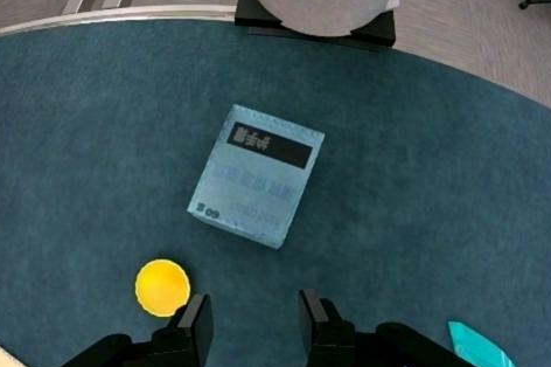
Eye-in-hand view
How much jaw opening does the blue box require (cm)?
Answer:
The blue box has a width of 6.9 cm.
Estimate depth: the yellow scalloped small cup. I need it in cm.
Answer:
From the lens, the yellow scalloped small cup is about 28.3 cm away.
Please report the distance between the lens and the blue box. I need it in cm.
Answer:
The blue box is at a depth of 22.4 cm.
